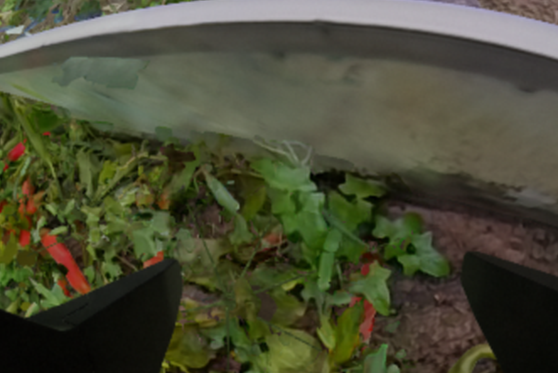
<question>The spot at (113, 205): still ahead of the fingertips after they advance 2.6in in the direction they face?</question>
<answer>yes</answer>
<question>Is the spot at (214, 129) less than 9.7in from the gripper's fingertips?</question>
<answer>yes</answer>
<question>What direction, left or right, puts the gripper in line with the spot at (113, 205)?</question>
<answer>left</answer>
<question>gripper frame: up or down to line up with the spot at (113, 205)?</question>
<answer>down</answer>
